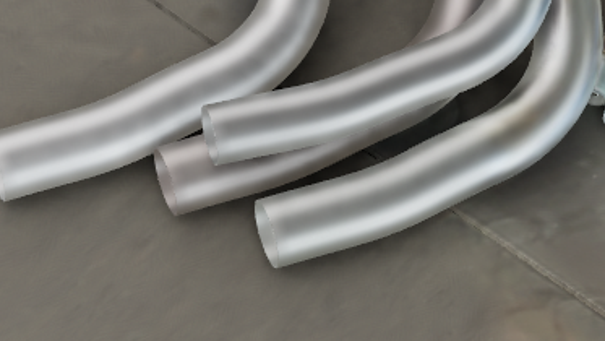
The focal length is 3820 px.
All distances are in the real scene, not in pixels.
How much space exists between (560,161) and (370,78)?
21.5 cm

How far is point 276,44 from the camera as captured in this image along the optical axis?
342.2cm

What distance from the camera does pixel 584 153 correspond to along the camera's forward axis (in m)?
3.462

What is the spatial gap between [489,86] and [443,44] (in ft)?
0.419

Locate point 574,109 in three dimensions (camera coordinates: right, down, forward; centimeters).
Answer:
(24.4, -5.4, 342.4)

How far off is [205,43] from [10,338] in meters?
0.342

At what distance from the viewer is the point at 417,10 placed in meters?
3.517

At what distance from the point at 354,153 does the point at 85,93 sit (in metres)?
0.250

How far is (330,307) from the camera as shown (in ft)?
11.084

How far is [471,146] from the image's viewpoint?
3.389m

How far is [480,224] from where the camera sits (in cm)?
342.4

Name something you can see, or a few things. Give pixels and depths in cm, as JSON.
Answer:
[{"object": "bent metal pipe", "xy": [41, 153], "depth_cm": 335.9}]

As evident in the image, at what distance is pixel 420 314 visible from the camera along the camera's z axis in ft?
11.092

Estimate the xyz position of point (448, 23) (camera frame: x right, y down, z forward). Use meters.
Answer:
(0.131, -0.132, 3.430)

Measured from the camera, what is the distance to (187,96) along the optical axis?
11.140 ft
